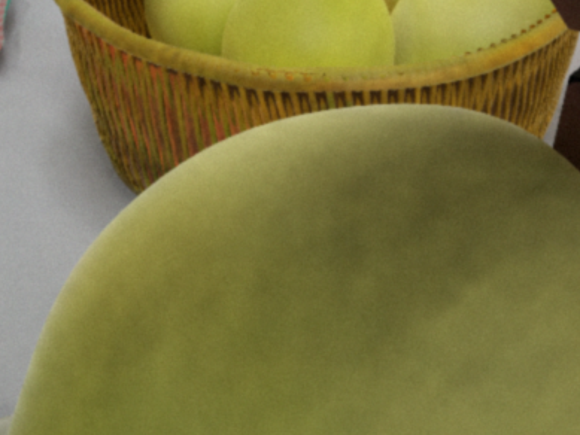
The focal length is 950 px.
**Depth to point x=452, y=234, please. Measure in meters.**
0.09 m.

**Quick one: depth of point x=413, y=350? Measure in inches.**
3 in.

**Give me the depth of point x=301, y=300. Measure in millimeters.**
89 mm.

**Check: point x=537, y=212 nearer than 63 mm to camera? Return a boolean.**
False

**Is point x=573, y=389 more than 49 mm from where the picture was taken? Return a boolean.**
True

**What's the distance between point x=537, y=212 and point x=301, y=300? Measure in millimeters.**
26 mm.

